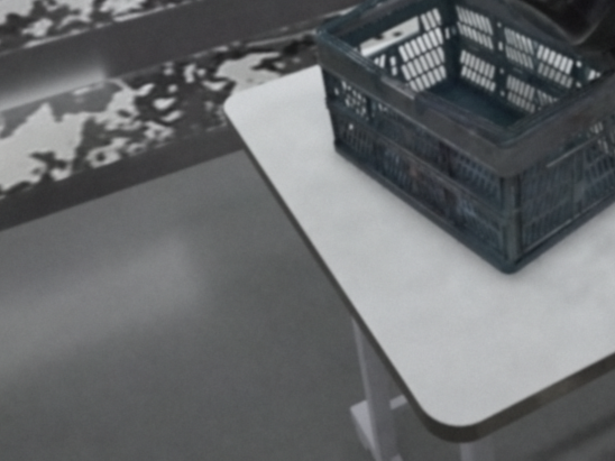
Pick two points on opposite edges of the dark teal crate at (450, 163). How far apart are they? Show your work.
True span ~ 35.1 cm
Opposite edges: (347, 12), (612, 204)
Span in pixels = sqrt((612 - 347)**2 + (204 - 12)**2) = 327 px
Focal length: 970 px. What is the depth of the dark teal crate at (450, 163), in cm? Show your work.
Distance = focal length * true span / span in pixels = 970 * 35.1 / 327 = 104.1 cm
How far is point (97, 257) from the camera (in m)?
2.141
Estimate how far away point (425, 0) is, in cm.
113.6
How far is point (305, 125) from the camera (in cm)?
119.2
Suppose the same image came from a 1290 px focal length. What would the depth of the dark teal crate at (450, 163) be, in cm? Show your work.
Distance = focal length * true span / span in pixels = 1290 * 35.1 / 327 = 138.5 cm
